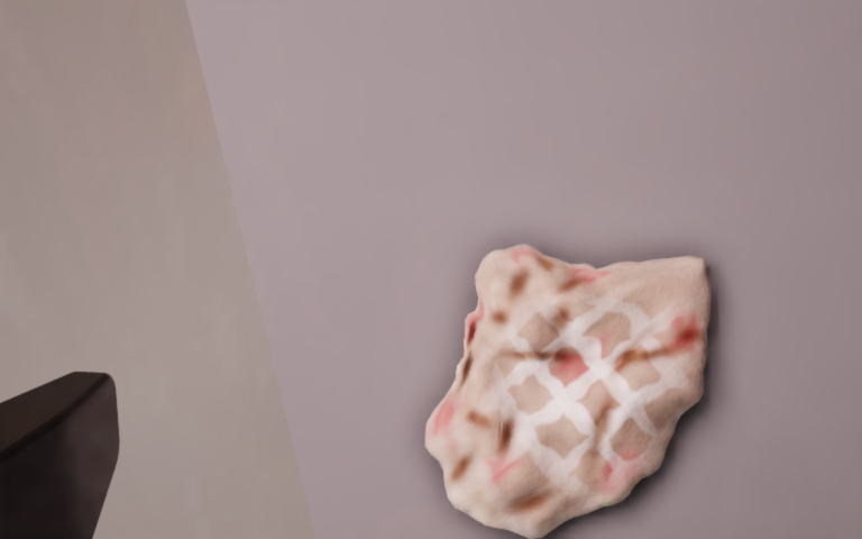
> How far sideways must you move the gripper to be aligned with the spot at pixel column 367, row 147?
A) right 4 cm B) left 4 cm
B) left 4 cm
> If the hand keeps moving straight where it points, how far until the fingertips are level with the spot at pixel column 529, row 513?
A) 130 cm B) 70 cm C) 38 cm D) 20 cm
D) 20 cm
> What left-right shift would put the TCP in line with the spot at pixel column 578, row 310?
A) right 4 cm B) left 4 cm
A) right 4 cm
